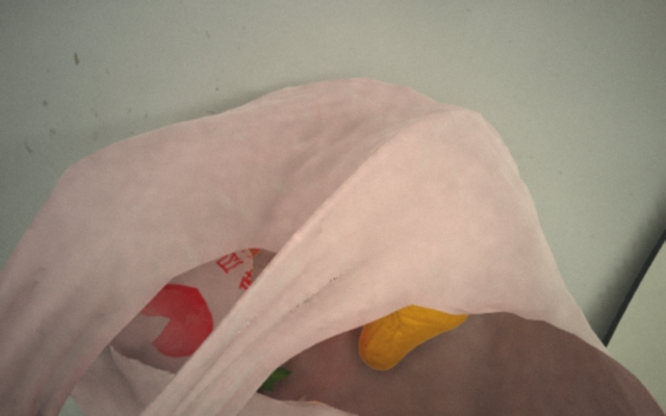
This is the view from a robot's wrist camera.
Pixel (425, 81) lies at roughly 43.3 cm from the camera.
The camera sees pixel (626, 140) at a depth of 40.3 cm.
Measured from the camera, pixel (420, 185) is 15.8 cm away.
The camera sees pixel (664, 353) at a depth of 32.3 cm.
The real-world distance between pixel (650, 198) and pixel (420, 185) is approximately 30.8 cm.
